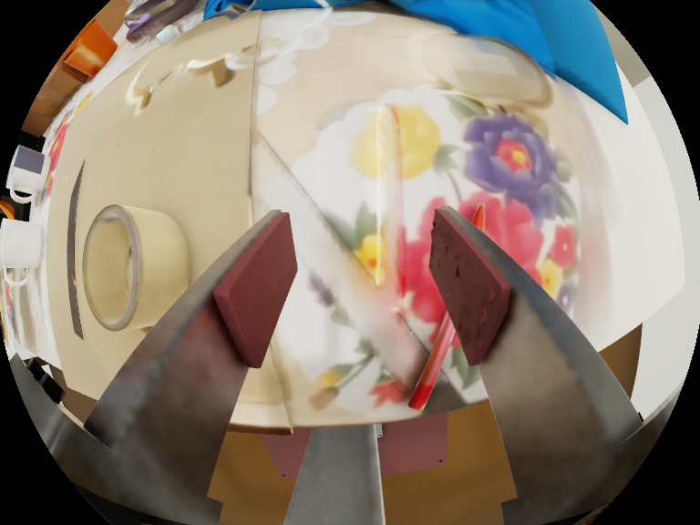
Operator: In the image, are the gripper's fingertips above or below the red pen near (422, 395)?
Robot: above
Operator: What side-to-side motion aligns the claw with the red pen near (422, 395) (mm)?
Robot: right by 44 mm
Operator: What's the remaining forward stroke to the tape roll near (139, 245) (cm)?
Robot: around 2.4 cm
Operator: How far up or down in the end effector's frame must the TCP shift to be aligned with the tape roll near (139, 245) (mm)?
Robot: down by 13 mm
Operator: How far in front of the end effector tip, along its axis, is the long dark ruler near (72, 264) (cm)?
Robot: around 5.6 cm
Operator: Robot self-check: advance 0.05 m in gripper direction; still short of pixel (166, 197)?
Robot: yes
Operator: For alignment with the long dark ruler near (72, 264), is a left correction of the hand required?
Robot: yes
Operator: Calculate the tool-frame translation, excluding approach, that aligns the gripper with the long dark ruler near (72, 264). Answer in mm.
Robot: left by 352 mm, down by 50 mm
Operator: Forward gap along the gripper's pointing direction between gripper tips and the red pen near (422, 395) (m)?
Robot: around 0.010 m
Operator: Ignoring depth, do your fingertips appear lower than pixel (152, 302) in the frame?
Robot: no
